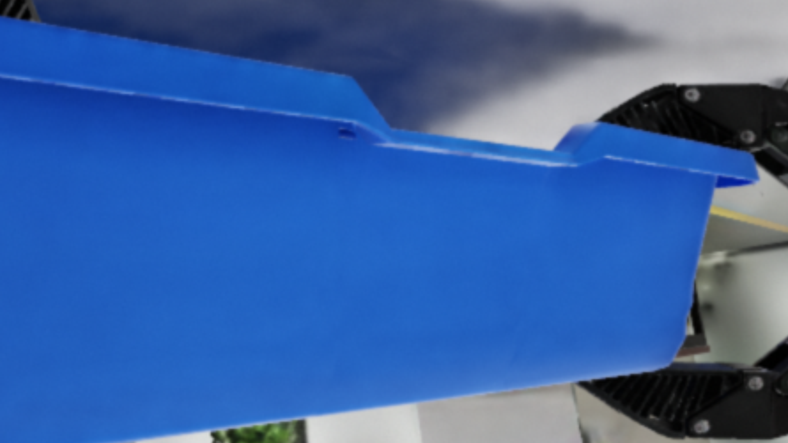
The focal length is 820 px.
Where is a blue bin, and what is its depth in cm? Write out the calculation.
Pixel: (154, 273)
Opposite edges: (159, 437), (226, 55)
Apparent span = √((226 - 159)² + (437 - 55)²) = 388 px
Actual span ≈ 8.1 cm
Depth = focal length × actual span / apparent span = 820 × 8.1 / 388 = 17.1 cm
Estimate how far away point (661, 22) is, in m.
0.30
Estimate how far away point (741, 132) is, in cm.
29.8
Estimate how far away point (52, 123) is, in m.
0.15
